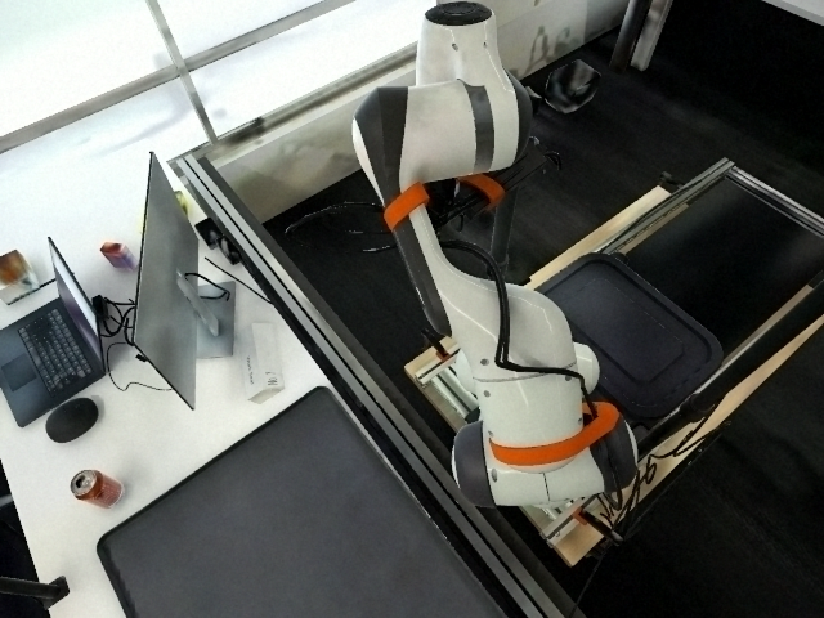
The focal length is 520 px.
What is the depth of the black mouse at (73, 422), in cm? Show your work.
Physical size ≈ 9.4 cm
Endpoints: (63, 403), (80, 436)
Size in the image = √((80 − 63)² + (436 − 403)²) = 37 px
Distance from the camera = focal length × physical size ÷ size in the image = 520 × 9.4 ÷ 37 = 132.1 cm
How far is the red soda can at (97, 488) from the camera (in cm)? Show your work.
Physical size ≈ 12.0 cm
Endpoints: (73, 479), (122, 498)
Size in the image = √((122 − 73)² + (498 − 479)²) = 53 px
Distance from the camera = focal length × physical size ÷ size in the image = 520 × 12.0 ÷ 53 = 117.7 cm
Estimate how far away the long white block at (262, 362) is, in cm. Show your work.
Physical size ≈ 10.0 cm
Endpoints: (242, 366), (279, 359)
Size in the image = √((279 − 242)² + (366 − 359)²) = 38 px
Distance from the camera = focal length × physical size ÷ size in the image = 520 × 10.0 ÷ 38 = 136.8 cm
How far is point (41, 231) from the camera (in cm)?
168.9
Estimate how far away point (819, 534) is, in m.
1.789
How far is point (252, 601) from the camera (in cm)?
108.9
